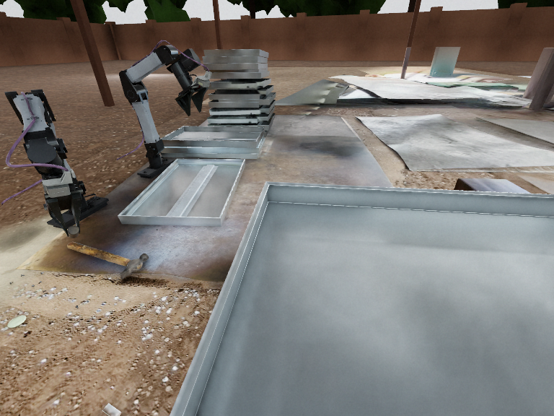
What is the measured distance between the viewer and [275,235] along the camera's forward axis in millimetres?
405

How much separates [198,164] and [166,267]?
81.8 cm

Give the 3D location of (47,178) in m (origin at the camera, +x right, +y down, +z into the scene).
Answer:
(-0.589, -0.075, 0.683)

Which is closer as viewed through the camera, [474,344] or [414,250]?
[474,344]

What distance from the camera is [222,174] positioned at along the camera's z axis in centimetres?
140.0

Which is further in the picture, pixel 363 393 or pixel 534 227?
pixel 534 227

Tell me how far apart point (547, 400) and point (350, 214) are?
29.8cm

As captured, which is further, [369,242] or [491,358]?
[369,242]

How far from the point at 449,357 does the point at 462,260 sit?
158 mm

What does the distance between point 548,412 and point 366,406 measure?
13.6cm

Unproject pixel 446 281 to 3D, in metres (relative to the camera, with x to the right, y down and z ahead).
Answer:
(0.203, 0.088, 0.319)

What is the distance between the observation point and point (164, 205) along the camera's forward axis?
1.131 m

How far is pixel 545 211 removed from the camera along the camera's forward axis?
0.439m

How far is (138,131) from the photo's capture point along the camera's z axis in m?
2.311

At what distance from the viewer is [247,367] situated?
9.14 inches

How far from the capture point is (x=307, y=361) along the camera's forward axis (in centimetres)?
23.7

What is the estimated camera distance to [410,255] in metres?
0.362
